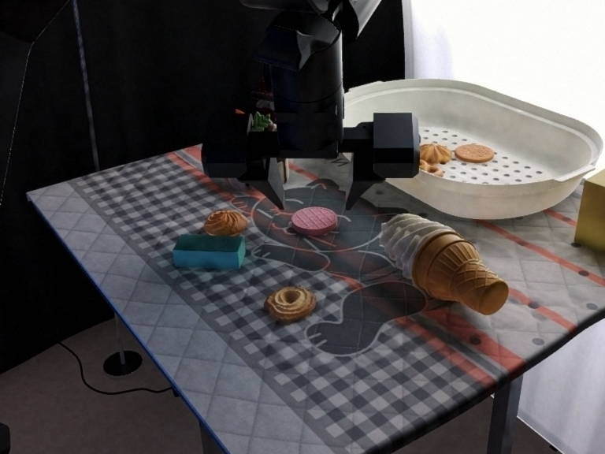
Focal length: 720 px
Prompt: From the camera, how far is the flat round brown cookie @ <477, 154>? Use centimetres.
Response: 80.6 centimeters

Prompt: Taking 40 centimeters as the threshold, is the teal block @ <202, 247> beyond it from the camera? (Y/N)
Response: Y

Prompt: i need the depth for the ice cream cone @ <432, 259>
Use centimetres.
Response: 55.9 centimeters

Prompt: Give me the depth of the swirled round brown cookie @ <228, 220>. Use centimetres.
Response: 68.9 centimeters

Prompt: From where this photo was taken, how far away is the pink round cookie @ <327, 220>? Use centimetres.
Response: 69.5 centimeters

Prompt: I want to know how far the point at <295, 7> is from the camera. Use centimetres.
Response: 49.6 centimeters

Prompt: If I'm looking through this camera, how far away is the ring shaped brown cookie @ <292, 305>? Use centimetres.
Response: 57.4 centimeters

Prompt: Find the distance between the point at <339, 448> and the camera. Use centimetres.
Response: 45.5 centimeters

